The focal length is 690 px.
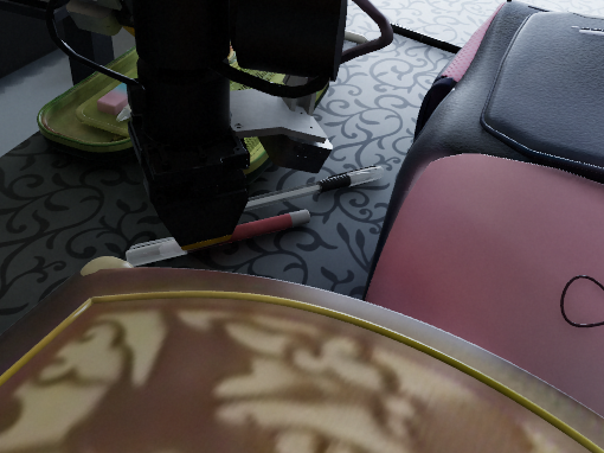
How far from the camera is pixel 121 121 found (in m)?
0.644

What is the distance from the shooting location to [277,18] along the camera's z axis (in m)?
0.383

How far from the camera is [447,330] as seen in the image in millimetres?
352

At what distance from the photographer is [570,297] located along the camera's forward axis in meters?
0.344

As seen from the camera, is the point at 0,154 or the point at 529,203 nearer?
the point at 529,203

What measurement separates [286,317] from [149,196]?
0.197 metres

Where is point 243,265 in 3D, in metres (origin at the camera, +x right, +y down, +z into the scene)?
(-0.043, 0.028, 0.535)

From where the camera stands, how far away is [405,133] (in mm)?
679

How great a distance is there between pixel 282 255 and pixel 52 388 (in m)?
0.287

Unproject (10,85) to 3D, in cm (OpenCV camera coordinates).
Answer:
(-61.3, -30.2, 151.5)

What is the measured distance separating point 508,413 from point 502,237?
4.93 inches

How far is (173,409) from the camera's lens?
0.253 meters

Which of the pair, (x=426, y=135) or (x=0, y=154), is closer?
(x=426, y=135)

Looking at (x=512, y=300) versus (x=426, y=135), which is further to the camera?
(x=426, y=135)

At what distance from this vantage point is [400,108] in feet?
2.343

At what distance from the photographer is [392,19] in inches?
34.68

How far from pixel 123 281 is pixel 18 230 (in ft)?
0.891

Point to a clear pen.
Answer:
(267, 199)
